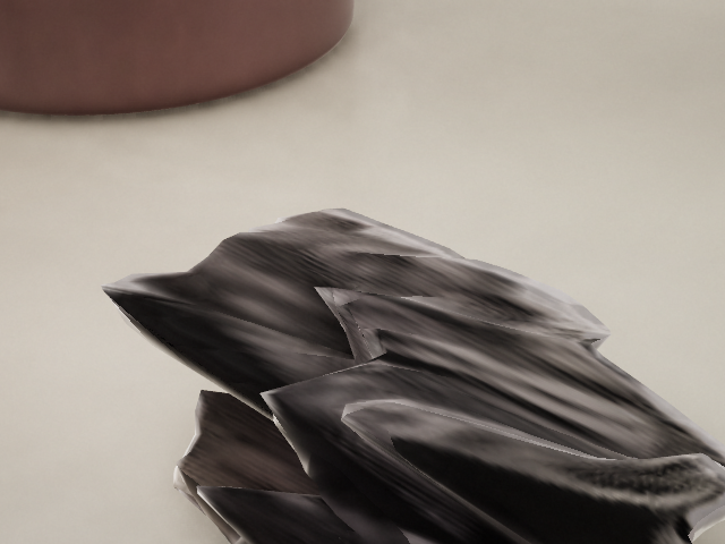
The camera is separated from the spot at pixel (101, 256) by 46.4 centimetres.
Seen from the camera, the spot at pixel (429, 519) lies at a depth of 30.9 centimetres.
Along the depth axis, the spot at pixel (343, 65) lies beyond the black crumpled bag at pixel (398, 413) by 28.2 centimetres.
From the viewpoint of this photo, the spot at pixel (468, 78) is 56.0 centimetres away.
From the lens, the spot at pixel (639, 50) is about 57.7 centimetres away.
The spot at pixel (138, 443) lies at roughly 38.8 centimetres from the camera.
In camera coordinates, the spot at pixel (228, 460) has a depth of 35.4 centimetres.
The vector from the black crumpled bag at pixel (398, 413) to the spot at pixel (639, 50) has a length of 31.1 centimetres.
